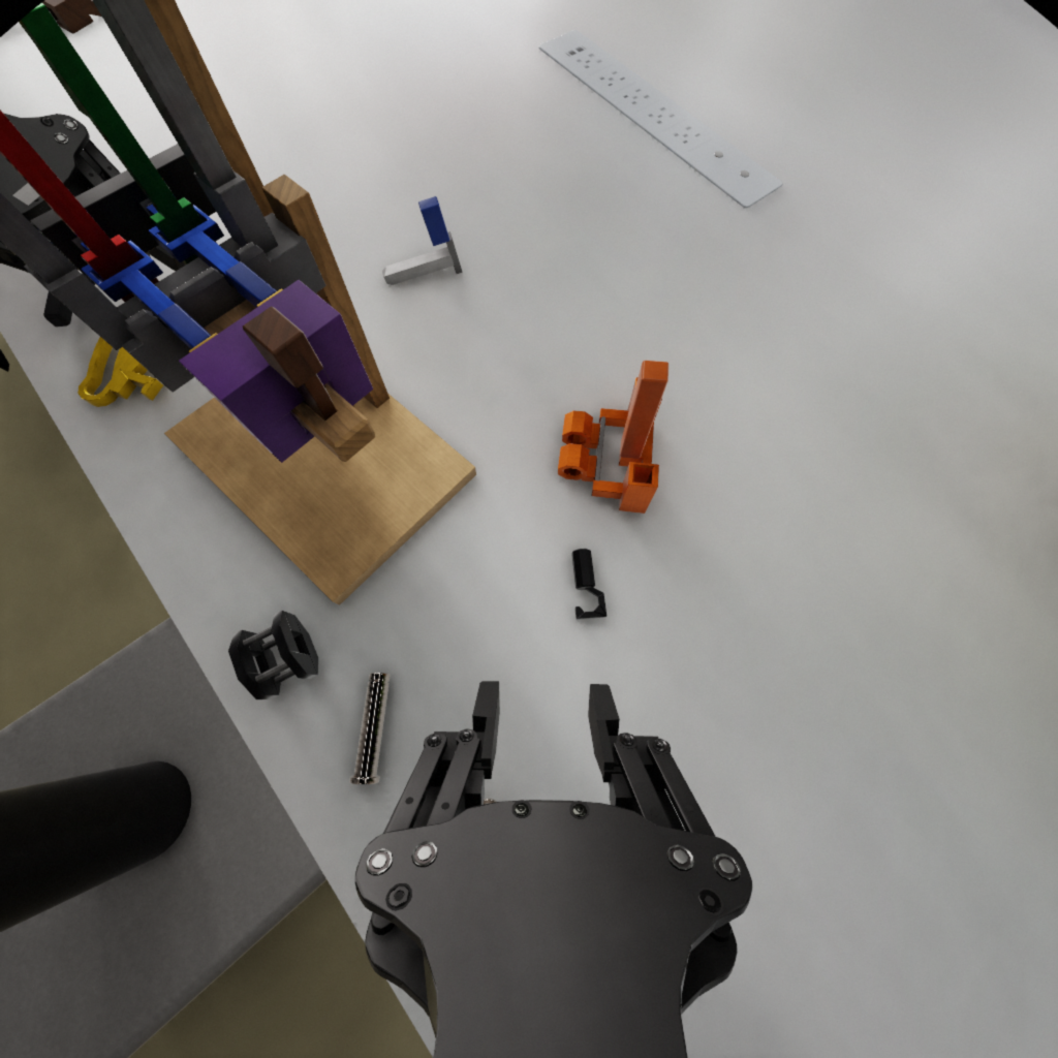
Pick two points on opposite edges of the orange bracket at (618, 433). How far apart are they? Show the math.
Real size ≈ 6.3 cm
Edges: (563, 428), (652, 437)
Size in pixels = sqrt((652 - 563)^2 + (437 - 428)^2) = 89 px
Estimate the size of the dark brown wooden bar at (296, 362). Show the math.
Real size ≈ 4.3 cm
Edges: (260, 314), (334, 413)
Size in pixels = sqrt((334 - 260)^2 + (413 - 314)^2) = 124 px
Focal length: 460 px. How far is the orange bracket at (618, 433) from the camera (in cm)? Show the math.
Distance from the camera = focal length * real size / size in pixels = 460 * 6.3 / 89 = 32.6 cm
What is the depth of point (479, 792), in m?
0.132
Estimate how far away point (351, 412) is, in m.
0.183
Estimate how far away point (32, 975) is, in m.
0.588
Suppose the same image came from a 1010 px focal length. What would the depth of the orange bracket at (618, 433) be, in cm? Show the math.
Distance from the camera = focal length * real size / size in pixels = 1010 * 6.3 / 89 = 71.5 cm
